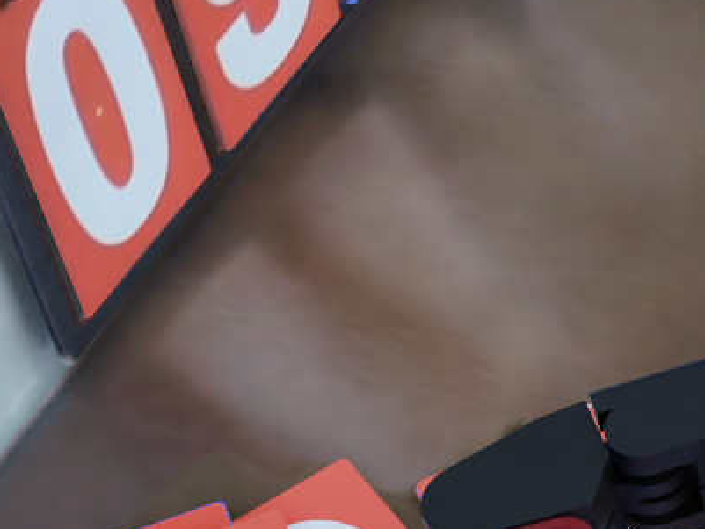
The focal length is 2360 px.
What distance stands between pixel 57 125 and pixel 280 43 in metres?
0.127

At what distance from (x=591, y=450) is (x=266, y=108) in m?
0.287

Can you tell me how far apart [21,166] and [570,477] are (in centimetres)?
22.6

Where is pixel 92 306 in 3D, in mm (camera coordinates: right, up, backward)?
(-89, -15, -814)

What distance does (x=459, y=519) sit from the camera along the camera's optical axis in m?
0.639

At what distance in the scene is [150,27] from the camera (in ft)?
2.642

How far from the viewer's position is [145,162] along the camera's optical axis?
2.694ft

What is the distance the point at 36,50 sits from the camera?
2.473 feet

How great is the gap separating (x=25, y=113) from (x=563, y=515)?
0.233m

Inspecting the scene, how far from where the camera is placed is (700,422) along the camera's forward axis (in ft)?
2.097

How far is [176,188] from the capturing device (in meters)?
0.842

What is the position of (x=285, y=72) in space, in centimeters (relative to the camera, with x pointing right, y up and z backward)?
(-2.5, 7.1, -88.1)

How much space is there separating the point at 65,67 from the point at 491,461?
8.38 inches

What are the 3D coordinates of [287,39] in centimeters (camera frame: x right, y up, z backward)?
(-2.4, 8.3, -87.7)

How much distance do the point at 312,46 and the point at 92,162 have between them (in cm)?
13.1

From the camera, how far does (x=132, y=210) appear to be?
821 mm

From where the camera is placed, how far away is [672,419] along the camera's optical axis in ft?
2.107

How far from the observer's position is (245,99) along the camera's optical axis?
2.825 feet
